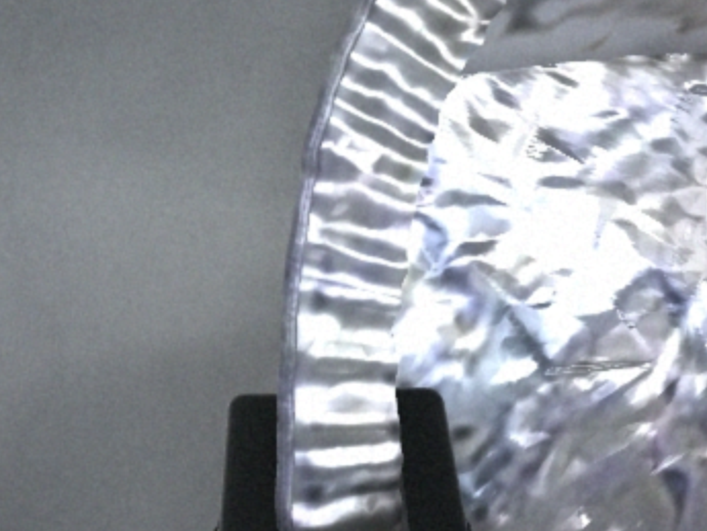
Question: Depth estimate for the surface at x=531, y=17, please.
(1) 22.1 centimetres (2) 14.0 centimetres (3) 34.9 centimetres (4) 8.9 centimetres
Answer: 2

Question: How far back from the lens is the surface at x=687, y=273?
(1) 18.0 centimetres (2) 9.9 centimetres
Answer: 1

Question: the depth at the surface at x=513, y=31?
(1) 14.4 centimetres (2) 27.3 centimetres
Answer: 1

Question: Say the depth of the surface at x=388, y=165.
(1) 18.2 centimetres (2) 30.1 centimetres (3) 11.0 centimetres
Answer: 3

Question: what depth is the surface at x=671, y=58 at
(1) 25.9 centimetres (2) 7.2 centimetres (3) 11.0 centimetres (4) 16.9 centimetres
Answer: 4

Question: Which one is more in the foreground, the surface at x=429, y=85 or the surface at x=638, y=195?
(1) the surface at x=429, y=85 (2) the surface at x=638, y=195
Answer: 1

